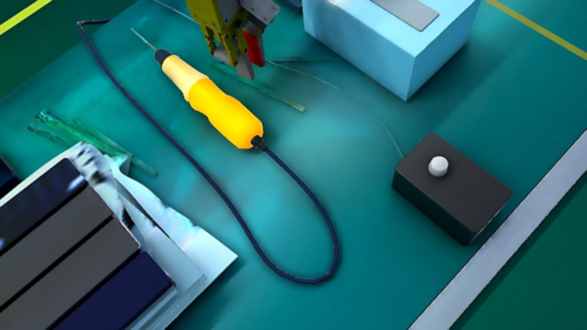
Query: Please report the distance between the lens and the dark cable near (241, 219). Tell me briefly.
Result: Depth: 22.4 inches.
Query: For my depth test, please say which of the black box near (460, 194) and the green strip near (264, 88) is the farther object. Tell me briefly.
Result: That's the green strip.
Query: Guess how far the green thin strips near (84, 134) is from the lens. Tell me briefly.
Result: Somewhere near 25.4 inches.
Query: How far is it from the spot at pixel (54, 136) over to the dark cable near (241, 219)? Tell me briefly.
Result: Just about 11.3 inches.
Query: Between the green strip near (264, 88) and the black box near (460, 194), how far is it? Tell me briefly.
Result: approx 11.4 inches
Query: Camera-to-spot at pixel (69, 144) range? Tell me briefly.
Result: Depth: 25.2 inches.
